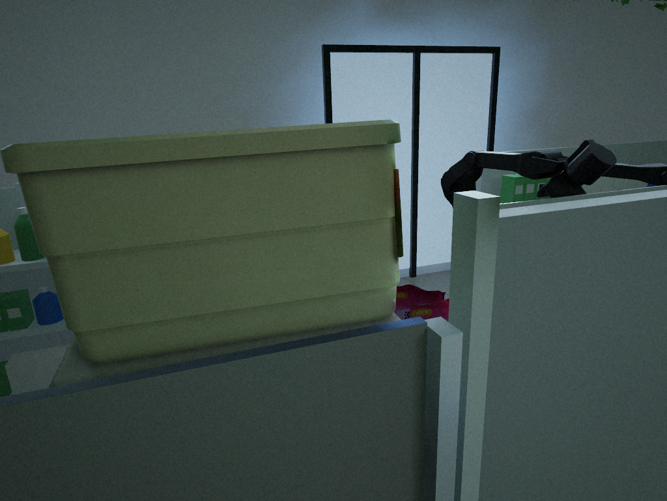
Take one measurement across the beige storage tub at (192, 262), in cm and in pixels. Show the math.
Actual span ~ 42.9 cm
Opposite edges: (41, 254), (402, 231)
Span in pixels = sqrt((402 - 41)**2 + (254 - 231)**2) = 362 px
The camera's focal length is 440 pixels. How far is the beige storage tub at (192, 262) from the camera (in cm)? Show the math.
Distance = focal length * actual span / span in pixels = 440 * 42.9 / 362 = 52.1 cm
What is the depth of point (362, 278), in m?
0.601
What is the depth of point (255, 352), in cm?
51.0
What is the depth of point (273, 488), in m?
0.559
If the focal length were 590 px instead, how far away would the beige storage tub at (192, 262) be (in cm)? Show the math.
Distance = focal length * actual span / span in pixels = 590 * 42.9 / 362 = 69.9 cm
